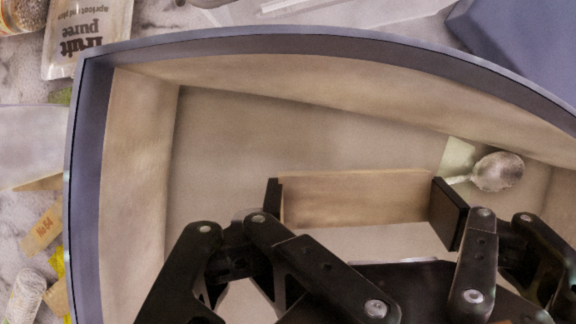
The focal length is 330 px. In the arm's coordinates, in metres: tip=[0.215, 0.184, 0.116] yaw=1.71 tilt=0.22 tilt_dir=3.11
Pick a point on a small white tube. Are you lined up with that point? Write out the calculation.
Small white tube: pixel (30, 278)
Going straight down, the gripper lands at: (337, 172)
Gap right in the image ≈ -0.256 m
Gap up in the image ≈ -0.081 m
Image right, in the arm's axes = (cos(yaw), sin(yaw)) = (cos(1.71), sin(1.71)) = (-0.139, 0.990)
Image up, in the arm's axes = (-sin(yaw), cos(yaw)) = (-0.990, -0.139)
Move = gap right × image right + gap up × image up = -0.256 × (-0.139, 0.990) + (-0.081) × (-0.990, -0.139) = (0.116, -0.242) m
New position = tip + move = (0.215, 0.184) + (0.116, -0.242) = (0.331, -0.058) m
Distance to move = √(0.116² + (-0.242)²) = 0.268 m
Lined up (within 0.02 m)? 0.268 ≥ 0.02, so no
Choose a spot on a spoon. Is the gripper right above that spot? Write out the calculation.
Spoon: pixel (494, 166)
Going straight down, the gripper lands at: (337, 172)
Gap right in the image ≈ 0.122 m
Gap up in the image ≈ 0.004 m
Image right, in the arm's axes = (cos(yaw), sin(yaw)) = (cos(1.71), sin(1.71)) = (-0.139, 0.990)
Image up, in the arm's axes = (-sin(yaw), cos(yaw)) = (-0.990, -0.139)
Move = gap right × image right + gap up × image up = 0.122 × (-0.139, 0.990) + 0.004 × (-0.990, -0.139) = (-0.021, 0.120) m
New position = tip + move = (0.215, 0.184) + (-0.021, 0.120) = (0.194, 0.304) m
Distance to move = √((-0.021)² + 0.120²) = 0.122 m
Lined up (within 0.02 m)? 0.122 ≥ 0.02, so no
